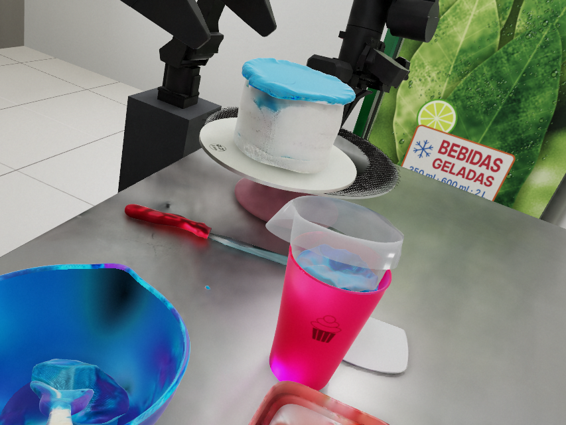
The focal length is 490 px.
<question>I want to know how far the red handled spatula near (176, 219) is from the camera. Tell me briefly.</question>
<answer>61.2 centimetres from the camera.</answer>
<question>At what distance from the camera does the spot at (473, 215) appear? Answer in a sentence.</question>
<answer>The spot at (473, 215) sits about 90.1 centimetres away.</answer>
<question>Depth estimate for the round white cake board near (241, 164), please. Answer in a sentence.</question>
<answer>It's about 58.3 centimetres away.</answer>
<question>Tell me whether the pink plastic cup near (305, 342) is closer to the camera than the black mesh disc near (363, 168).</question>
<answer>yes</answer>
<question>How far does the spot at (237, 392) lie from the point of view of this shot? Answer in a sentence.</question>
<answer>The camera is 42.7 centimetres from the spot at (237, 392).</answer>
<question>How far into the scene is the spot at (171, 296), counting from the camera? Tell me briefly.</question>
<answer>About 51.0 centimetres from the camera.</answer>
<question>Which has the lower depth value, the spot at (474, 213) or the spot at (253, 147)? Answer in a sentence.</question>
<answer>The closer one is the spot at (253, 147).</answer>
